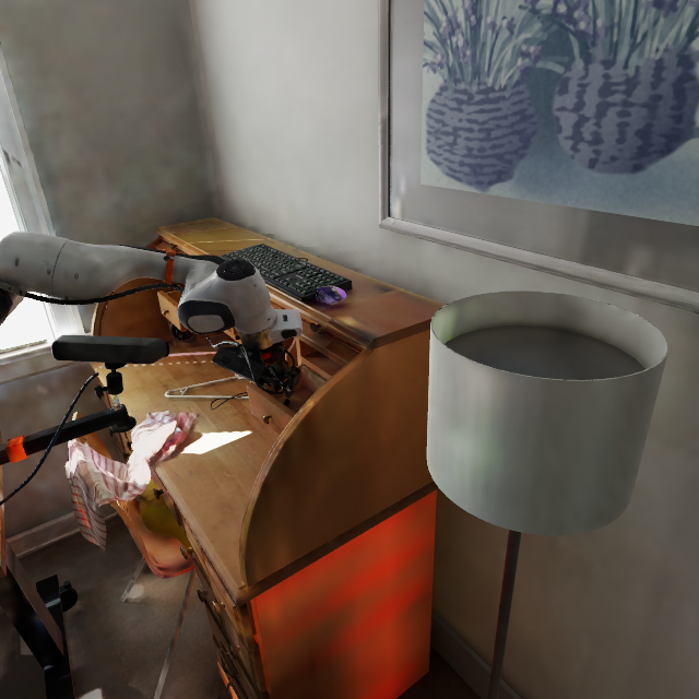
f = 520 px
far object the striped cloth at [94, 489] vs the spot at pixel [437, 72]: The striped cloth at [94, 489]
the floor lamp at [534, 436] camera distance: 611 mm
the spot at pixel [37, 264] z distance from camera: 911 mm
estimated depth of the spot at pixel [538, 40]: 801 mm
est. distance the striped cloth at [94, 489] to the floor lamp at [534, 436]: 1037 mm
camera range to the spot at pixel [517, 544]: 868 mm
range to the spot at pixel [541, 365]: 730 mm
